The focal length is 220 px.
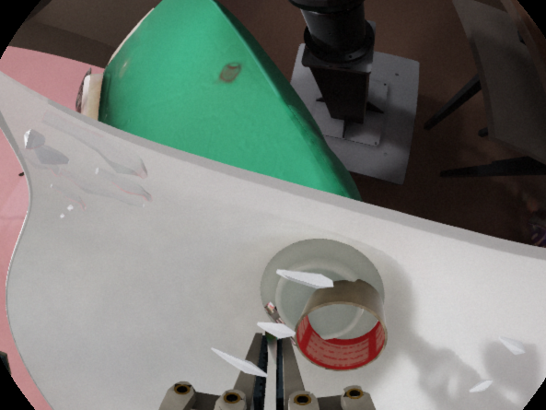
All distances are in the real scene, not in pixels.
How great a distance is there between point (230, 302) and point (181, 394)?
15.1 centimetres

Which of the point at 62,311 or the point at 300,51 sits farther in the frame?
the point at 300,51

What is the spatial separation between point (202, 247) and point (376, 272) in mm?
157

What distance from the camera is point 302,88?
0.761 meters

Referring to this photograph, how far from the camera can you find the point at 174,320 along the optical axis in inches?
5.84

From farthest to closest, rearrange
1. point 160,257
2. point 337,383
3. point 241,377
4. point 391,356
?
1. point 337,383
2. point 391,356
3. point 160,257
4. point 241,377

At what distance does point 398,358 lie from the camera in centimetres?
12.8

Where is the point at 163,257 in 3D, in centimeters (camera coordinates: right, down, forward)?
(-6.3, 3.0, 11.2)

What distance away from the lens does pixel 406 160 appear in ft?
2.133

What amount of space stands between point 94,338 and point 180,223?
12.1cm

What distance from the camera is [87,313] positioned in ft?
0.291

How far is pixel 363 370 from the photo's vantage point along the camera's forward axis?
155mm

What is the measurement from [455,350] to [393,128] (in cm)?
75.9

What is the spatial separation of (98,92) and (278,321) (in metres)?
0.583

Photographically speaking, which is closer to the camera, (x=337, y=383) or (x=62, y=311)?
(x=62, y=311)

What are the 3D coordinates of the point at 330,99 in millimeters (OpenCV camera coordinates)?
(155, -292, 538)

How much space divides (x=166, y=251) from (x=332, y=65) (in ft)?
1.315

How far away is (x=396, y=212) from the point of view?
1.6 centimetres

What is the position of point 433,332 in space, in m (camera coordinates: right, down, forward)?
(0.097, 0.077, 0.091)

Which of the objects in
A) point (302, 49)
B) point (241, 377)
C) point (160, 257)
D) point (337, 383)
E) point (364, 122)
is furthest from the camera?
point (302, 49)

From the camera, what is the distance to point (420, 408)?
0.248ft

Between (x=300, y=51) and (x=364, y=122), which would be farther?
(x=300, y=51)

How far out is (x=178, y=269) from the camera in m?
0.132
